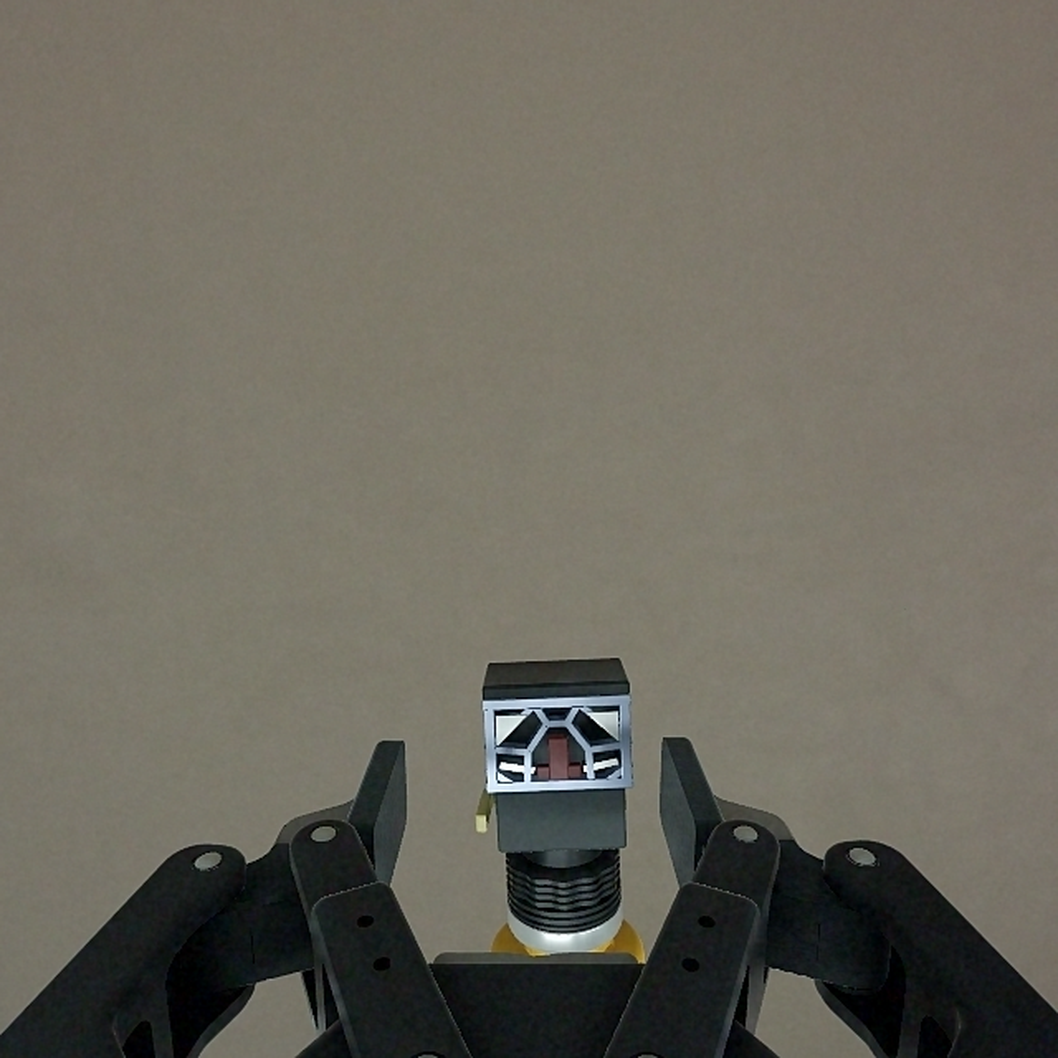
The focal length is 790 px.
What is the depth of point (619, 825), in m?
0.188
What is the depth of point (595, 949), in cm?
19.4
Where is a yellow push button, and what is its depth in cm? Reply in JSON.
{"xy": [572, 706], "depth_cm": 18.5}
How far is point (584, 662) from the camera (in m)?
0.203
